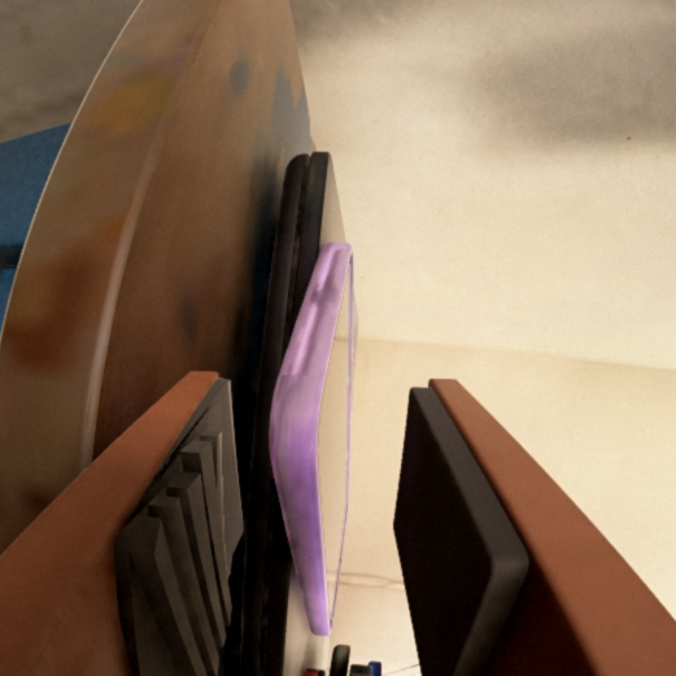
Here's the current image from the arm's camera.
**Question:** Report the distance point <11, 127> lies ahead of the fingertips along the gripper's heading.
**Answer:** Measured along the approach axis, the fingertips are short of point <11, 127> by 20.0 centimetres.

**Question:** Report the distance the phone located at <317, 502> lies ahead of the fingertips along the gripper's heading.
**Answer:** Measured along the approach axis, the fingertips are short of the phone located at <317, 502> by 1.8 centimetres.

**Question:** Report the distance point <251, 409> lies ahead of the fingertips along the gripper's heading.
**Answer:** Measured along the approach axis, the fingertips are short of point <251, 409> by 6.5 centimetres.

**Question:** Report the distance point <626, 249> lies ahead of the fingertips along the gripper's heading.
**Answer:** Measured along the approach axis, the fingertips are short of point <626, 249> by 28.4 centimetres.

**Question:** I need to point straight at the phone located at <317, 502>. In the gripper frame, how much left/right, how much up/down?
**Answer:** To line the gripper up with the phone located at <317, 502> in its own frame, it should move 0.1 centimetres to the left and 2.1 centimetres down.

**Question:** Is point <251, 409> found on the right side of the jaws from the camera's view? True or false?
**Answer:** false

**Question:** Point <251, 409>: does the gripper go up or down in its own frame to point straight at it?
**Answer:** In the gripper's own frame, pointing straight at point <251, 409> requires the gripper to move down.

